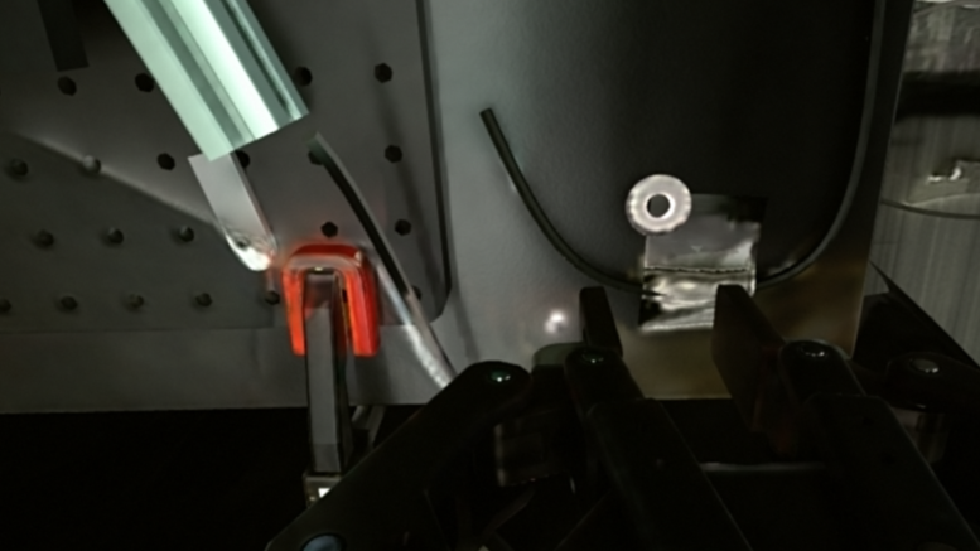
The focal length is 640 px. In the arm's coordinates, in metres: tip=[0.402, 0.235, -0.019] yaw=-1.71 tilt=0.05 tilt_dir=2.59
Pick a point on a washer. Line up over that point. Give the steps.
Washer: at (633, 204)
Spot straight below the gripper: (630, 234)
Gap right in the picture: about 0.000 m
Gap up in the picture: about 0.012 m
Picture right, in the arm's axes = (cos(yaw), sin(yaw)) = (cos(-1.71), sin(-1.71)) = (-0.139, -0.990)
Picture up, in the arm's axes = (-sin(yaw), cos(yaw)) = (0.990, -0.139)
Move = gap right * picture right + gap up * picture up = 0.000 * (-0.139, -0.990) + 0.012 * (0.990, -0.139) = (0.012, -0.002) m
Target = tip + move = (0.402, 0.235) + (0.012, -0.002) = (0.414, 0.233) m
Length of the move = sqrt(0.012^2 + (-0.002)^2) = 0.012 m
Lined up before moving (within 0.02 m)? 0.012 < 0.02, so yes
